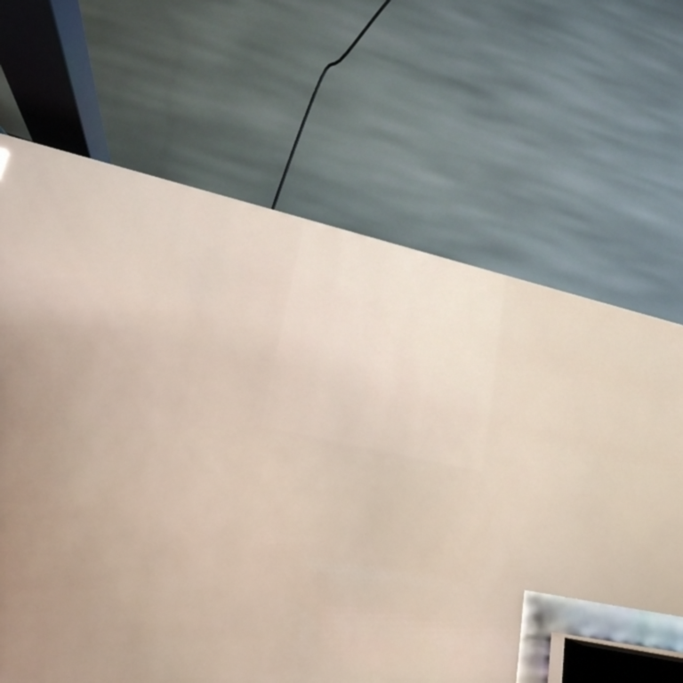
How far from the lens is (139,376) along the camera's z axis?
0.353 meters

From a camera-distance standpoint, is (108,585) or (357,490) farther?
(357,490)

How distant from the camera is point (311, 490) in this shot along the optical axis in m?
0.364

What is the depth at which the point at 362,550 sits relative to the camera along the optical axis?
1.194 ft

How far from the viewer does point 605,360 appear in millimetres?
432

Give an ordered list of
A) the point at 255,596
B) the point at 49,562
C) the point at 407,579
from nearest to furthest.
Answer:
the point at 49,562 < the point at 255,596 < the point at 407,579

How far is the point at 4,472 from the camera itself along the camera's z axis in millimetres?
327

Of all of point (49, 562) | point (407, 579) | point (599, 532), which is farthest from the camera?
point (599, 532)

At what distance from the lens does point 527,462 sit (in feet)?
1.317

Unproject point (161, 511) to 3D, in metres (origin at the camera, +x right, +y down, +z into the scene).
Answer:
(-0.098, 0.093, 0.341)

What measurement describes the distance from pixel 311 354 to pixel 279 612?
14.6cm

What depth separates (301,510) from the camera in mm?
360

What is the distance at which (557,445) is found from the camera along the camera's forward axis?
16.11 inches

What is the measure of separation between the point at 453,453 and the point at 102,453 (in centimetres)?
20.5

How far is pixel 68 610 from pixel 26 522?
0.164 ft

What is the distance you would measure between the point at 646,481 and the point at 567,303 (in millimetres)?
129

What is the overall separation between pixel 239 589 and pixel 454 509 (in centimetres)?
13.5

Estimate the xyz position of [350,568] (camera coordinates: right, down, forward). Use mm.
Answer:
(5, 130, 360)

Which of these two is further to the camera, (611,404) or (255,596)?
(611,404)

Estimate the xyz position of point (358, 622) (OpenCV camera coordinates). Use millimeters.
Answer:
(10, 159, 355)

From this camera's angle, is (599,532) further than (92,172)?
Yes

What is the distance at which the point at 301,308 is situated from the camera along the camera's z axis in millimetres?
385

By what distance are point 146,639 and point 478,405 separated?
0.233 metres
